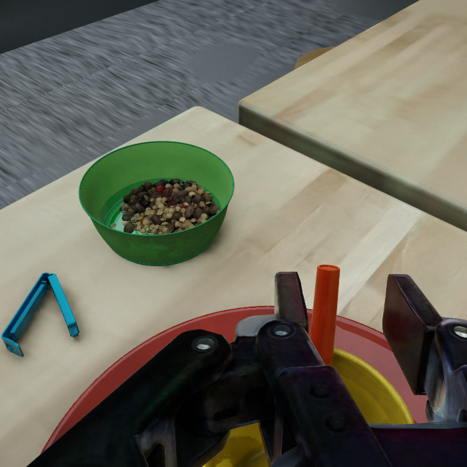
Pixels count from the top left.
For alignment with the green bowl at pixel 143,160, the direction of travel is left.
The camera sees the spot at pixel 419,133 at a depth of 56 cm.
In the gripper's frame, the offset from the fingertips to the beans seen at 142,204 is 12 cm left, 4 cm down and 27 cm forward.
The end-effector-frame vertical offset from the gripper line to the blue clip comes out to 8 cm down.
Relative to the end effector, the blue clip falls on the left.
